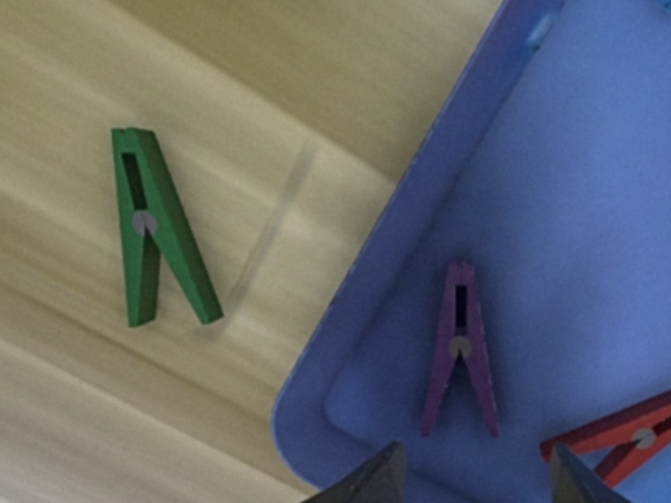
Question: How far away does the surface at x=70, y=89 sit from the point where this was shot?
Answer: 22.7 centimetres

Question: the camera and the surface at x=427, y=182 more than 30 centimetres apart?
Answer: no

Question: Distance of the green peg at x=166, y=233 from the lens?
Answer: 21.0 centimetres

